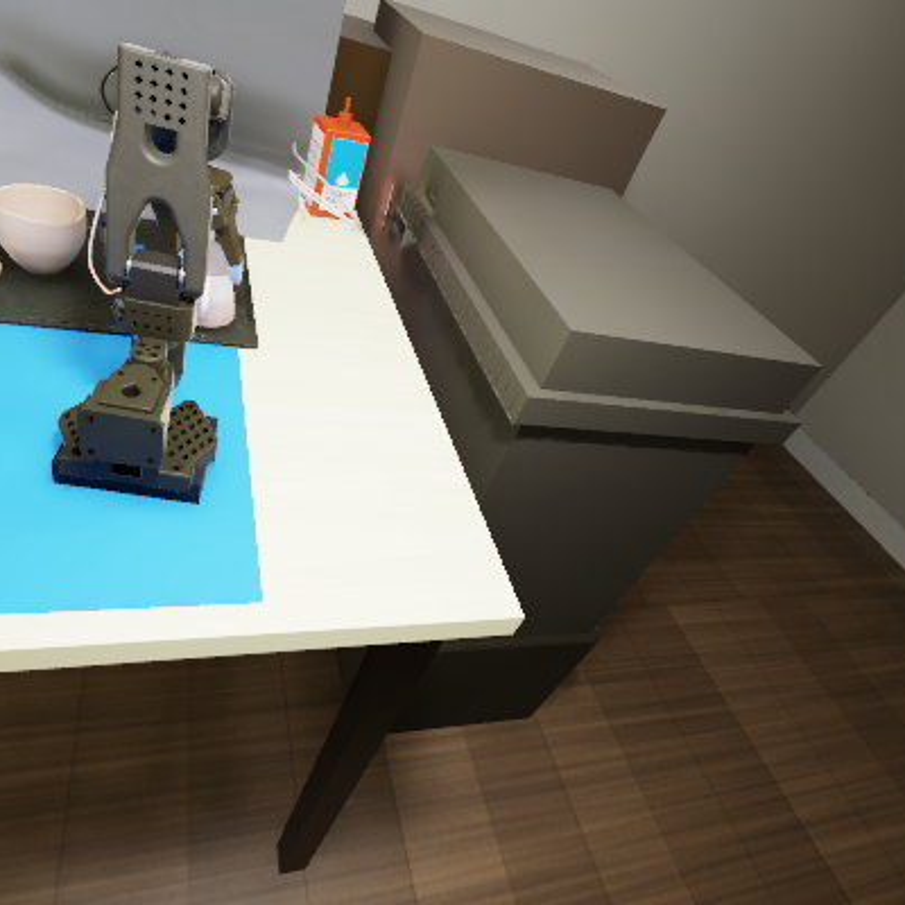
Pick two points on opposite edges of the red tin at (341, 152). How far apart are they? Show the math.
Physical size ≈ 8.1 cm
Edge pixels: (310, 145), (365, 158)
Size in pixels = √((365 - 310)² + (158 - 145)²) = 57 px
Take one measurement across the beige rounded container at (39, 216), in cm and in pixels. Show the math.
Physical size ≈ 9.0 cm
Edge pixels: (36, 185), (36, 273)
Size in pixels = 273 - 185 = 88 px
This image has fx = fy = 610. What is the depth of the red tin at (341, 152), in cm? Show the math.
Depth = focal length · physical size / size in pixels = 610 · 8.1 / 57 = 86.7 cm
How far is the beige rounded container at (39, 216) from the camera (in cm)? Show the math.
Depth = focal length · physical size / size in pixels = 610 · 9.0 / 88 = 62.4 cm
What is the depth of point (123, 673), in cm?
107.9
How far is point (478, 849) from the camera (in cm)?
102.7
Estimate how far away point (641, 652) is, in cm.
144.1
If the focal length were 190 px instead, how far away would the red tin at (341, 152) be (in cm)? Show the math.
Depth = focal length · physical size / size in pixels = 190 · 8.1 / 57 = 27.0 cm
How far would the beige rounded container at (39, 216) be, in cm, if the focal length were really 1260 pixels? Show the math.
Depth = focal length · physical size / size in pixels = 1260 · 9.0 / 88 = 128.9 cm
